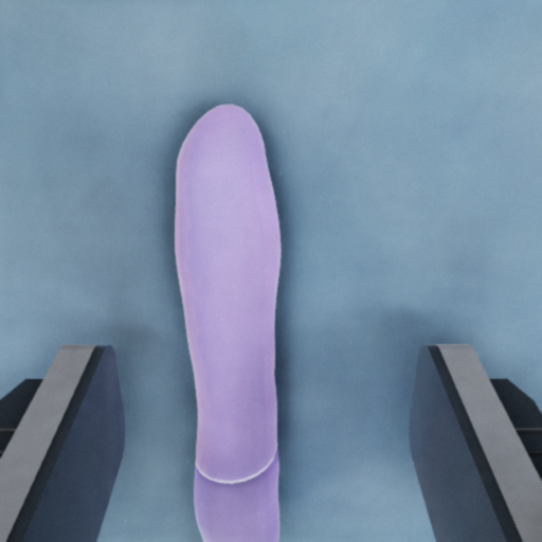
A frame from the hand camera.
The photo places the purple pen at x=214, y=191 at a depth of 8.1 centimeters.
From the viewpoint of this photo, point x=102, y=368 is 9.0 centimeters away.
Of point x=6, y=128 and point x=139, y=468, the one sitting further away is point x=139, y=468.
